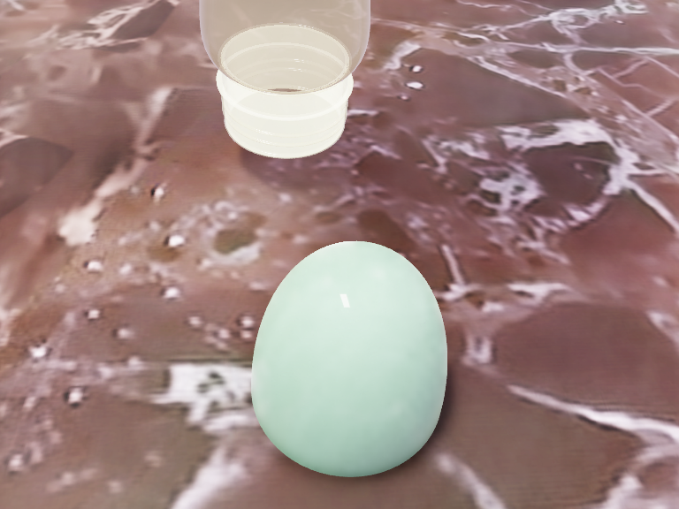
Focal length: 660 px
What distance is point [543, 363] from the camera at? 0.221 m
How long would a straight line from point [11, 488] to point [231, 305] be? 0.085 m
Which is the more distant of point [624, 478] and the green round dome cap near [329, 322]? Point [624, 478]
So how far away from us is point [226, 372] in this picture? 0.212 m
